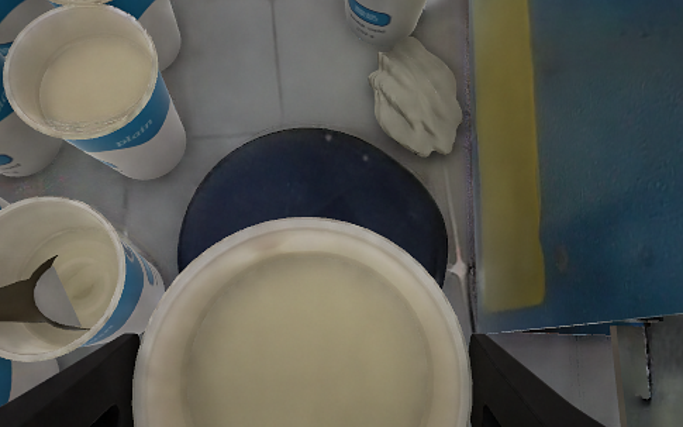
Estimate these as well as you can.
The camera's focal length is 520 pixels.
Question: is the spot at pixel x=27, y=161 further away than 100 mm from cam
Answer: Yes

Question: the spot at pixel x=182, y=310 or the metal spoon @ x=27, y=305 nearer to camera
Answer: spot at pixel x=182, y=310

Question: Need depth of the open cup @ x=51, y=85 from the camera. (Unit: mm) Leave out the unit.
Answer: 267

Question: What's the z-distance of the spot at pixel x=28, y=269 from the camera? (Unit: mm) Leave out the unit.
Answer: 257

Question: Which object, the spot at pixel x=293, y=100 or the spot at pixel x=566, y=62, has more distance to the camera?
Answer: spot at pixel x=293, y=100

